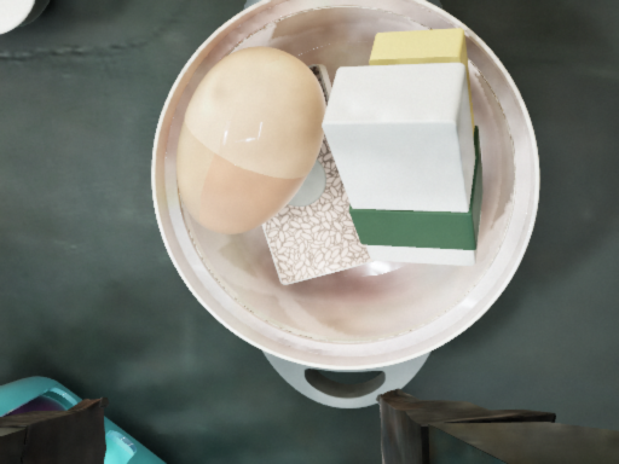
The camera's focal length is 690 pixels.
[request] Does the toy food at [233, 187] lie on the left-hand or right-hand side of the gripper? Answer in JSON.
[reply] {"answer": "left"}
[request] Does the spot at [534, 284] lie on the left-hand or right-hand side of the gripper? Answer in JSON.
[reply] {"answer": "right"}
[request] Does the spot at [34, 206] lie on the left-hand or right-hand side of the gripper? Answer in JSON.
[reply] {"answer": "left"}
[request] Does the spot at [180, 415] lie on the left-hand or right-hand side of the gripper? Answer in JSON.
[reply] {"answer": "left"}
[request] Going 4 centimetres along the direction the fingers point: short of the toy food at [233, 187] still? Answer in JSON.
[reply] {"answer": true}
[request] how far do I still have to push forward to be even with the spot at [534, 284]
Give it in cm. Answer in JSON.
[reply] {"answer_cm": 13.9}
